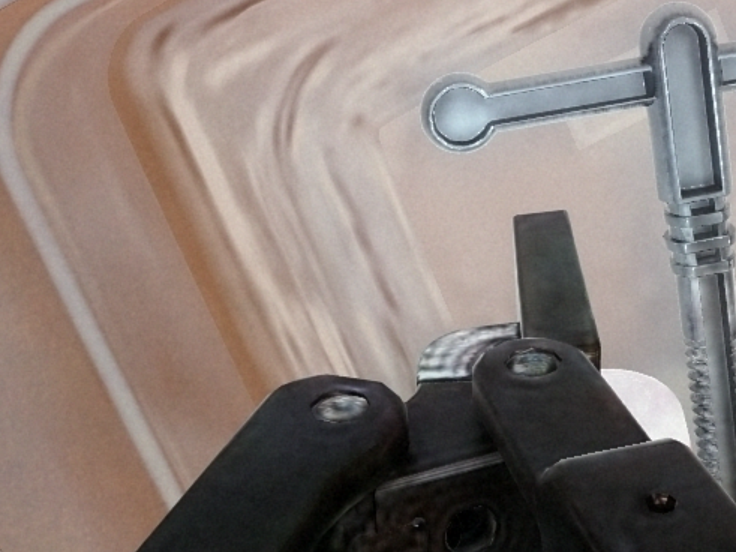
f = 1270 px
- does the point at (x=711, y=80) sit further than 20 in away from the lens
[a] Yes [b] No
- b
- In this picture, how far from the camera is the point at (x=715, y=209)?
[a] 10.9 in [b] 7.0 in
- a
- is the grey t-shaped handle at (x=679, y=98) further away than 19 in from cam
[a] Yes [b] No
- b
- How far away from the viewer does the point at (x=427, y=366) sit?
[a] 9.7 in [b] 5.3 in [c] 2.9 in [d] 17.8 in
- b
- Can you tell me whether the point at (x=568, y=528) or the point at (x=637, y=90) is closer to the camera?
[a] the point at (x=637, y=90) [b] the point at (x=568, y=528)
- b
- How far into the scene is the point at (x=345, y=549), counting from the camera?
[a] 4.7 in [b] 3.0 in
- a
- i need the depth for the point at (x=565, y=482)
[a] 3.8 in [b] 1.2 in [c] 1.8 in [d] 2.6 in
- a
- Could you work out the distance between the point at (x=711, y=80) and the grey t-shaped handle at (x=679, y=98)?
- 0.4 in.
